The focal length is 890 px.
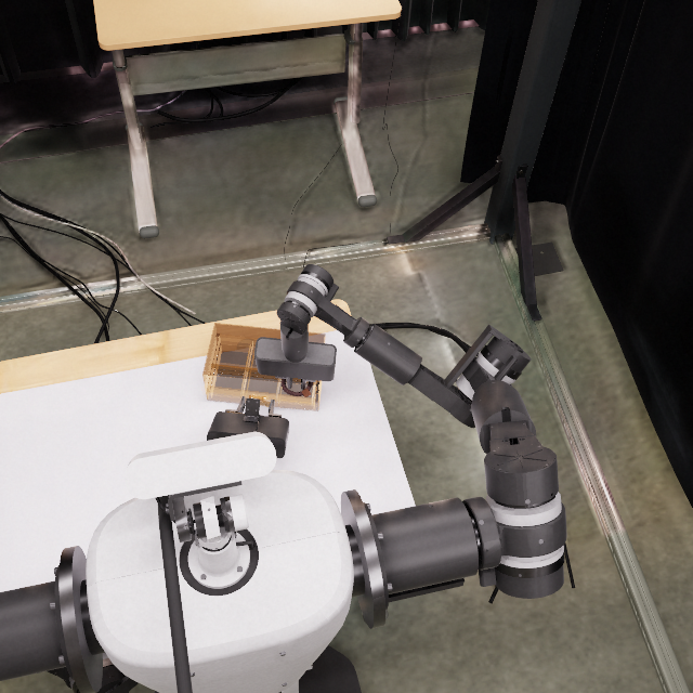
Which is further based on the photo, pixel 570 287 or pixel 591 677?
pixel 570 287

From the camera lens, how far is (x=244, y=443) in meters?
0.922

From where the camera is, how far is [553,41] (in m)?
2.287

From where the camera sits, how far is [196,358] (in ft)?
6.340

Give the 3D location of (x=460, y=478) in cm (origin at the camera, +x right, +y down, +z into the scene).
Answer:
(31.5, 36.3, 245.5)

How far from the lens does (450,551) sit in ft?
3.648

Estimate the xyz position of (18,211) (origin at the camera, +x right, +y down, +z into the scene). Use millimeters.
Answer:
(-1082, -445, 2938)

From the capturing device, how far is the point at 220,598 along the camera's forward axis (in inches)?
39.50

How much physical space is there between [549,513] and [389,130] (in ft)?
7.626

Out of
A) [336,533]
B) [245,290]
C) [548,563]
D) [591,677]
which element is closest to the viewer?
[336,533]

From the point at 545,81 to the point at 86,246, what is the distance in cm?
150.5

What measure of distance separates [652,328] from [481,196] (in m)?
0.936

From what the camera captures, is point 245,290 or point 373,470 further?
point 245,290

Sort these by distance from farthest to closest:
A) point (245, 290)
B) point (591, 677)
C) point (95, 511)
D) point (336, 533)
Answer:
point (245, 290) → point (591, 677) → point (95, 511) → point (336, 533)

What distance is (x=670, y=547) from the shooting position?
2365 mm

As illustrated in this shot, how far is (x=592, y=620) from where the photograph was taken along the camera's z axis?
7.366 feet

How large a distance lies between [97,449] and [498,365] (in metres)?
0.837

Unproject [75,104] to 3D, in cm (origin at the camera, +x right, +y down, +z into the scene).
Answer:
(-98.8, -88.2, 324.0)

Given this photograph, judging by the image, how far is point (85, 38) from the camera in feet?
10.406

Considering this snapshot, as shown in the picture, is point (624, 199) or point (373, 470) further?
point (624, 199)

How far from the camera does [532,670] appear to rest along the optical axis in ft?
7.119

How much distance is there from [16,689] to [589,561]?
4.778 ft

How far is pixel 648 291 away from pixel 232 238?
131.9 centimetres
